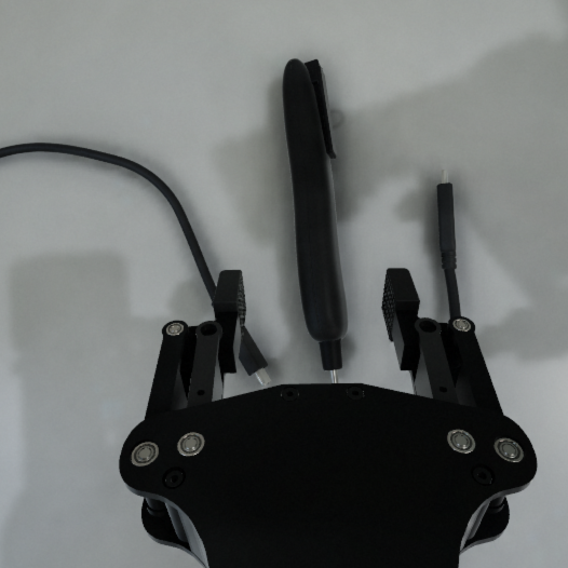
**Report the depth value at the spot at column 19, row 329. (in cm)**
~23.2 cm

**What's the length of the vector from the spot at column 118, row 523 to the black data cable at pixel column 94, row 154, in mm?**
~171 mm

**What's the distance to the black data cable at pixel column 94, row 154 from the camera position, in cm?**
~22.7 cm

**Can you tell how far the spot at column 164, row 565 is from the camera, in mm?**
~207 mm

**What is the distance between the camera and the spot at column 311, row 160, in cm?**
~19.7 cm

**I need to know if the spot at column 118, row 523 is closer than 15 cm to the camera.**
No

